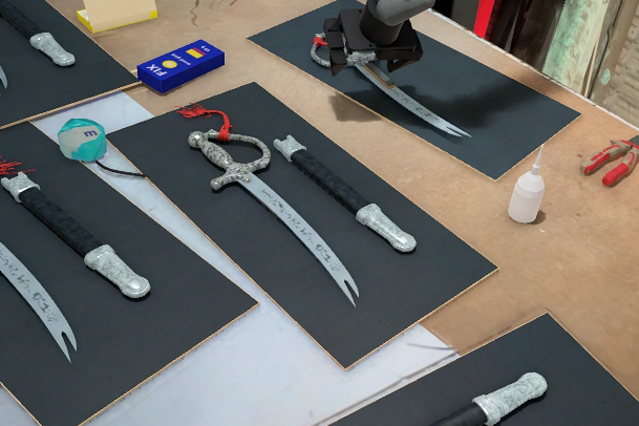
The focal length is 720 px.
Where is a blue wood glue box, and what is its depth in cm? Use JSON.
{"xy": [158, 75], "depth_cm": 107.9}
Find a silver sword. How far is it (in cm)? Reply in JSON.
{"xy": [373, 76], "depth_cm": 117.1}
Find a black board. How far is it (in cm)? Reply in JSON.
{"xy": [314, 220], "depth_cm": 93.6}
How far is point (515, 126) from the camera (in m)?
1.136
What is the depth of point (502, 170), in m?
1.054
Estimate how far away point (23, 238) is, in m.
0.858
